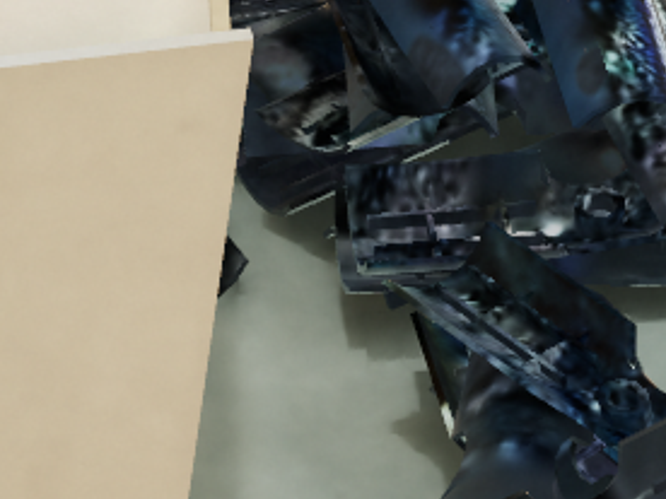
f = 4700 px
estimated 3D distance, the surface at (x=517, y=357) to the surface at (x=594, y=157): 4.4 in.
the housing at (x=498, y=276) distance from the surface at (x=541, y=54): 3.6 in.
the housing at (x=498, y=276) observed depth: 43.2 in.
